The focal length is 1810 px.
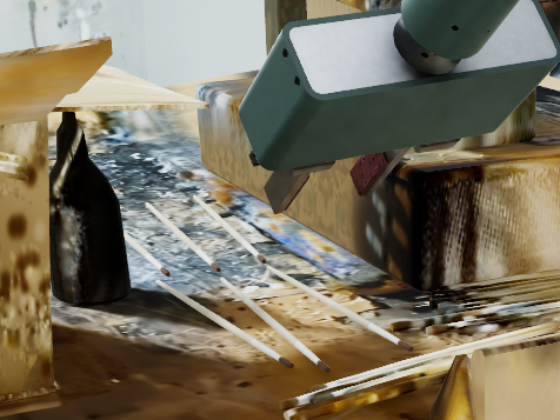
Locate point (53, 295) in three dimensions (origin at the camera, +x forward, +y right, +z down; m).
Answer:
(1.214, -0.152, 0.058)

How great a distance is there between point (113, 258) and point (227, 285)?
0.263ft

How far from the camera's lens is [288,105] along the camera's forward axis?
88.7 centimetres

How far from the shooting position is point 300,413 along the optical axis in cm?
97.6

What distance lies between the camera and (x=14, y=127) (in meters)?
0.988

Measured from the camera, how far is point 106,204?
1193 mm

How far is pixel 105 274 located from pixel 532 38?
38.1 cm

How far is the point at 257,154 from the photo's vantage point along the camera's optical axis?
0.928 metres

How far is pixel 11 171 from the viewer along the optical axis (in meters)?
0.993

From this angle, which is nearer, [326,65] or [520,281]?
[326,65]

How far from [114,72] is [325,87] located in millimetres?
297

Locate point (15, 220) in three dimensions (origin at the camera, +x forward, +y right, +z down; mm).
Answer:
(1006, -147, 6)

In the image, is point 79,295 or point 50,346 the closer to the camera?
point 50,346

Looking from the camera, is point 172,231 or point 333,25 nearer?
point 333,25

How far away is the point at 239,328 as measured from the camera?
112.4cm

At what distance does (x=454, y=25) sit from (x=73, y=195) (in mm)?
397

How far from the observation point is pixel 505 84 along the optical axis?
935 millimetres
